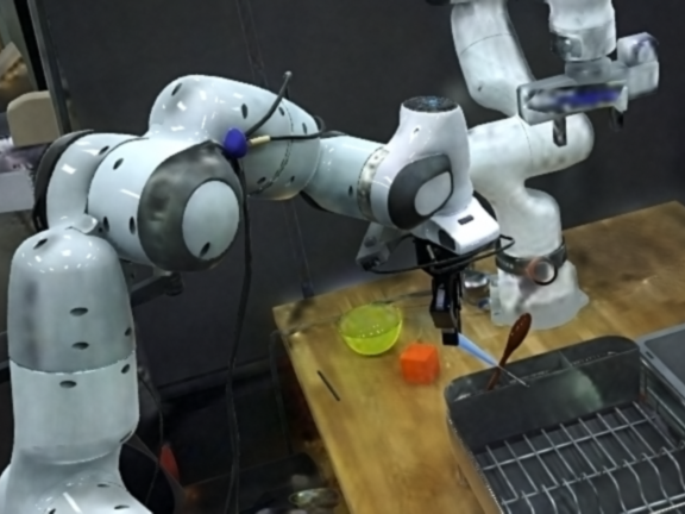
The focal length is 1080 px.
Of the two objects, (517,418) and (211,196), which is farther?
(517,418)

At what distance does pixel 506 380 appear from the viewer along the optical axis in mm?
1598

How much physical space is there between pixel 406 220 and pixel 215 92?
1.126ft

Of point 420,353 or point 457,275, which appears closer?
point 457,275

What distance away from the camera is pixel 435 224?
4.431 ft

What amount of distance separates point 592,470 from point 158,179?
35.42 inches

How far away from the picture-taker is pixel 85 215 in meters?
0.96

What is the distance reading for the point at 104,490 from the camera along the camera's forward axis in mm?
1017

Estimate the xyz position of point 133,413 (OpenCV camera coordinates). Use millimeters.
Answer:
(-189, 142, 989)

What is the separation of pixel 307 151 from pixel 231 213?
170 millimetres

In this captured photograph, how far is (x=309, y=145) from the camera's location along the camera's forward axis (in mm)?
1094

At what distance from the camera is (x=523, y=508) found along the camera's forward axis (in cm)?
151.6

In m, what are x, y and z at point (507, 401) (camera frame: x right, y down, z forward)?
(0.242, 0.212, 1.589)

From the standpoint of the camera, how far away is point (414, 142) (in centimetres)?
128.0

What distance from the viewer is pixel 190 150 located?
3.117 feet

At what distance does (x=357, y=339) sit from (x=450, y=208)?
659 millimetres
